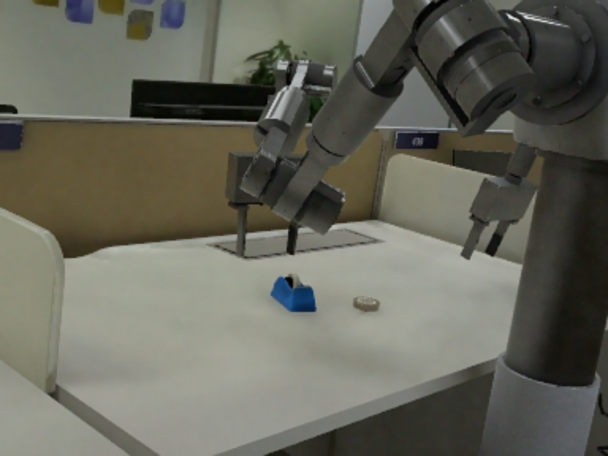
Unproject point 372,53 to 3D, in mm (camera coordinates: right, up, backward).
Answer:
(84, 214, -1059)

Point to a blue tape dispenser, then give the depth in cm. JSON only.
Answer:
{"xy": [296, 303], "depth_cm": 158.1}

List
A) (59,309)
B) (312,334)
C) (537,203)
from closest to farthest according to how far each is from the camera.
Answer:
(59,309) → (537,203) → (312,334)

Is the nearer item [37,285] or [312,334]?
[37,285]

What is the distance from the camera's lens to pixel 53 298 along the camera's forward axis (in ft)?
3.651

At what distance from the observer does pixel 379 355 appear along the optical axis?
142.4cm

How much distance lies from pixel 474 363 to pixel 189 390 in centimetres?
51.6

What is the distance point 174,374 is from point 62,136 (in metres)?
0.689

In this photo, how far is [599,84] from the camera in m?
1.082

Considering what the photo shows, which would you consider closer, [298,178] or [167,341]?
[298,178]

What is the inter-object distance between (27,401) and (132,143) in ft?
2.810

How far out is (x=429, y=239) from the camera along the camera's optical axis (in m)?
2.358

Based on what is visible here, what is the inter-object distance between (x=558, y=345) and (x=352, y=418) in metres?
0.332

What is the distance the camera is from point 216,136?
6.606ft

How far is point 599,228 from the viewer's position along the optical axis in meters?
1.247

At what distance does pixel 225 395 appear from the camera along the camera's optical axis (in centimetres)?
118.8

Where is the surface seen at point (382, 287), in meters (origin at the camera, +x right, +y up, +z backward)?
(0.166, -0.126, -1.828)

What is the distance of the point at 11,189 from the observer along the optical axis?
65.48 inches
